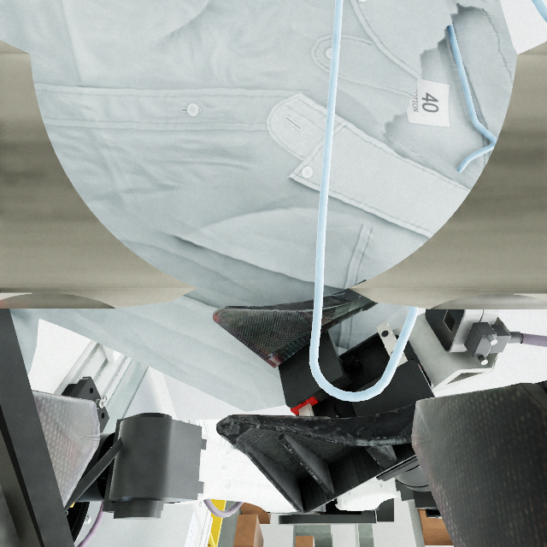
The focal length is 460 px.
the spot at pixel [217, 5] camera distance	34.7 centimeters.
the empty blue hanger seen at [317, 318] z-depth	23.4 centimeters.
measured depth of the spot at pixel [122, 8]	33.5 centimeters.
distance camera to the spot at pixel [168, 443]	41.4 centimeters.
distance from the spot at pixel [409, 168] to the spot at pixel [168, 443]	31.5 centimeters.
